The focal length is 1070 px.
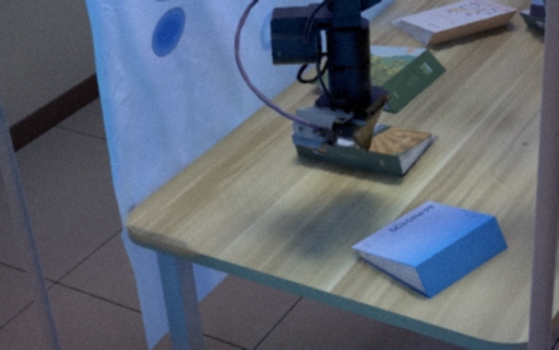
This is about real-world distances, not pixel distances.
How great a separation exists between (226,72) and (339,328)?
3.145 ft

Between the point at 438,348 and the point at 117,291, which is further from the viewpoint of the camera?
the point at 117,291

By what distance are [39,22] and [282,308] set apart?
130.6 cm

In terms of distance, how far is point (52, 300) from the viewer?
2609 mm

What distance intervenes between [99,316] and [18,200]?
1149 millimetres

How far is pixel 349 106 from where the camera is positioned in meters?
1.400

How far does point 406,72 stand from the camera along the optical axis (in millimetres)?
1790

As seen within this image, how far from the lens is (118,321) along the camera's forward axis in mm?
2519

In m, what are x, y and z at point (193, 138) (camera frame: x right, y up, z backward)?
(-0.132, 0.056, -1.638)

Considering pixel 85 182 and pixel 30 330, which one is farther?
pixel 85 182

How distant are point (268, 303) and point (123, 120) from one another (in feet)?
3.772

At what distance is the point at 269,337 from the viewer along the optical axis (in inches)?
95.45

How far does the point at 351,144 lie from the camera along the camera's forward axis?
1562mm

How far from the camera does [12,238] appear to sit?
2.856 m

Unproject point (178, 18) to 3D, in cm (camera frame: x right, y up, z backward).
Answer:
(-14.4, 22.3, -151.6)

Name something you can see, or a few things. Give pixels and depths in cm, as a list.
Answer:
- light blue photo album (415, 254): 133.9 cm

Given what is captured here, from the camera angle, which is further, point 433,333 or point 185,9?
point 185,9

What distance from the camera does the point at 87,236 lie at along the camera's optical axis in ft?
9.306
